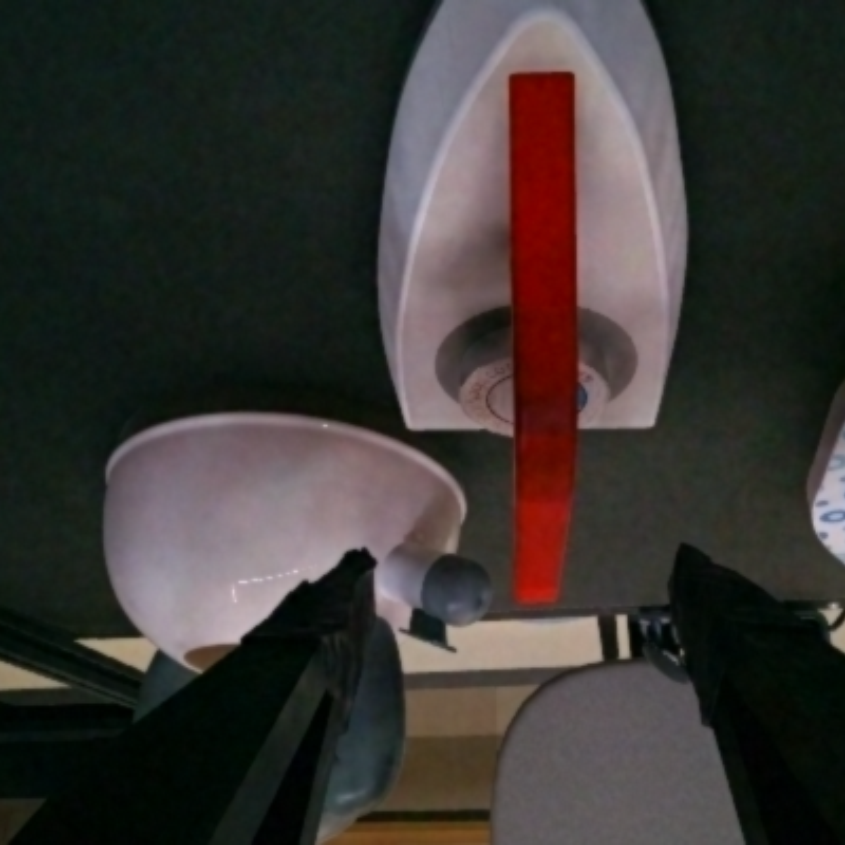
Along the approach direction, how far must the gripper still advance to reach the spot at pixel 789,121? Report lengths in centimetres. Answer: Roughly 5.9cm
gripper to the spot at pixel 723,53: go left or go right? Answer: Right
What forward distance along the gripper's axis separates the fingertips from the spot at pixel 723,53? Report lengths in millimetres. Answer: Roughly 53mm
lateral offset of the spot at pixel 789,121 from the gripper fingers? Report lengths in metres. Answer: Right by 0.054m
